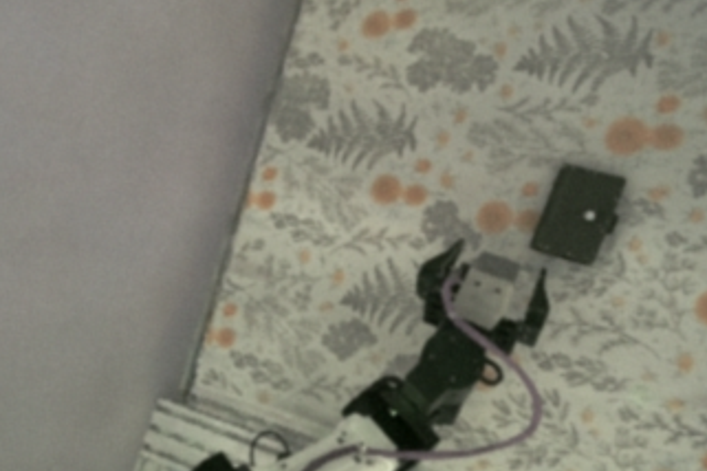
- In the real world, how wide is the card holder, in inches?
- approximately 3.1 inches
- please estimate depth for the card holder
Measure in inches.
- approximately 29.2 inches
